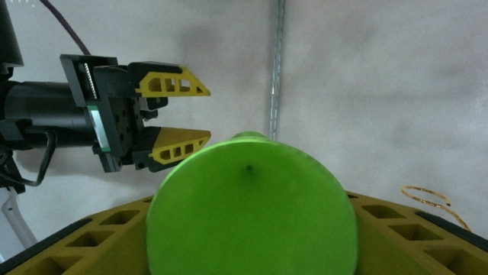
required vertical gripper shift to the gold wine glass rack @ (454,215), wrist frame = 10.0 centimeters down.
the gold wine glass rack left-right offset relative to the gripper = 24.9 centimeters right.
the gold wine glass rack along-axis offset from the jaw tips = 6.5 centimeters.
